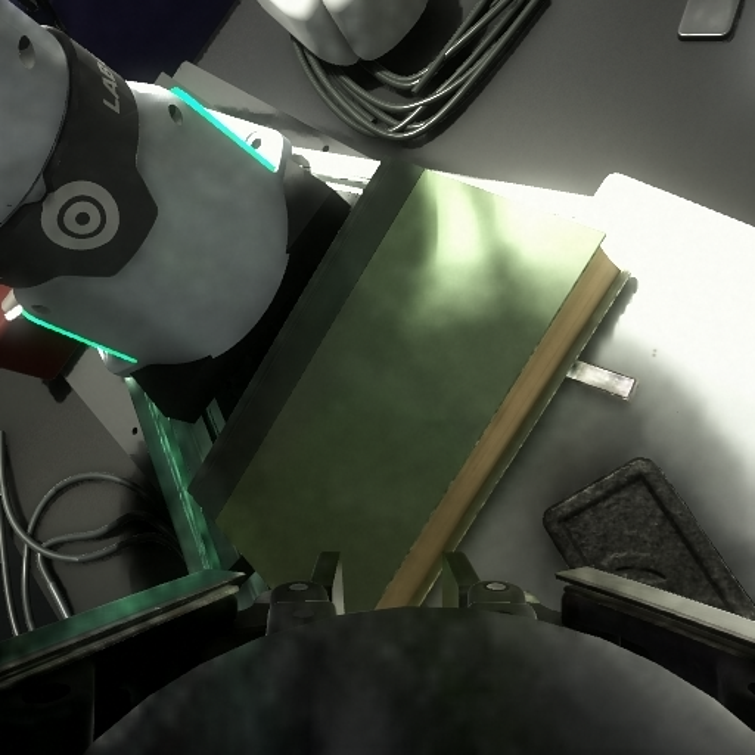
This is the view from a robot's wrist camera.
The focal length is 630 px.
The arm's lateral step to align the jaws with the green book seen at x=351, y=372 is 1.7cm to the left.
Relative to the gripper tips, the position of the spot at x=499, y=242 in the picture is higher.
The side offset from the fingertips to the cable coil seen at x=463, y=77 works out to 5.3cm to the right.
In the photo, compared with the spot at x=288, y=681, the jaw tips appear higher.
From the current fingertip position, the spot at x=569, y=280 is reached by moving 7.6cm to the right, 10.2cm up and 8.0cm forward.
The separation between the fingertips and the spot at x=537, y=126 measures 32.2cm.
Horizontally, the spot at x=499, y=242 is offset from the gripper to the right.
